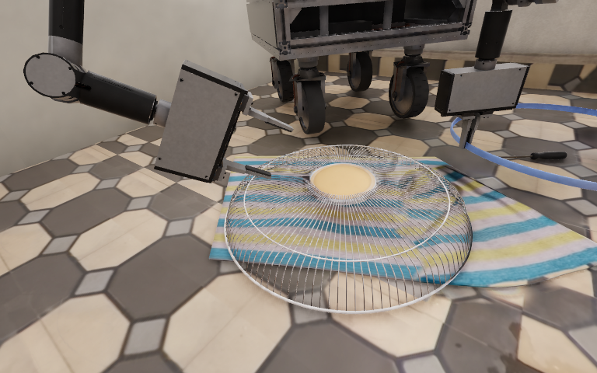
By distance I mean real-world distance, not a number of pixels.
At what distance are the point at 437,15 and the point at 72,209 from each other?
42.02 inches

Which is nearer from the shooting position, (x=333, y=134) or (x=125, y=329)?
(x=125, y=329)

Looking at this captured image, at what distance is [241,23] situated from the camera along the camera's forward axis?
1252mm

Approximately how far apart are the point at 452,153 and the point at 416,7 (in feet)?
1.709

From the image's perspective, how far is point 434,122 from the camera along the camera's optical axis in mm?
898

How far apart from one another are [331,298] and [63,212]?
59.8 cm

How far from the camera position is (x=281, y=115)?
41.20 inches

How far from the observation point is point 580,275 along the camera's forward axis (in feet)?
1.313

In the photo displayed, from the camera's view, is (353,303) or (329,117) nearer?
(353,303)

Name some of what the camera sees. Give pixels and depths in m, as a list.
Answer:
- blue ring [490, 156]: 0.598 m
- black screwdriver [541, 155]: 0.659 m
- white wire fan cage [350, 188]: 0.491 m

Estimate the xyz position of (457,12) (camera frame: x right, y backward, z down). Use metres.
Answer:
(0.402, -0.724, -0.442)

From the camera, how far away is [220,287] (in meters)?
0.422

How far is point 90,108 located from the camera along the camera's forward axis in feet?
2.932

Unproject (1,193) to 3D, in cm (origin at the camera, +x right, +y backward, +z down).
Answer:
(-72.4, -69.6, 1.8)

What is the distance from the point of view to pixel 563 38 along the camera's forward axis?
1020 millimetres

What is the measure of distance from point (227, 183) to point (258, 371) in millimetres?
424

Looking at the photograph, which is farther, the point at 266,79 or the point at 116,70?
the point at 266,79

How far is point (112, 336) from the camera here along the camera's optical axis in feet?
1.212
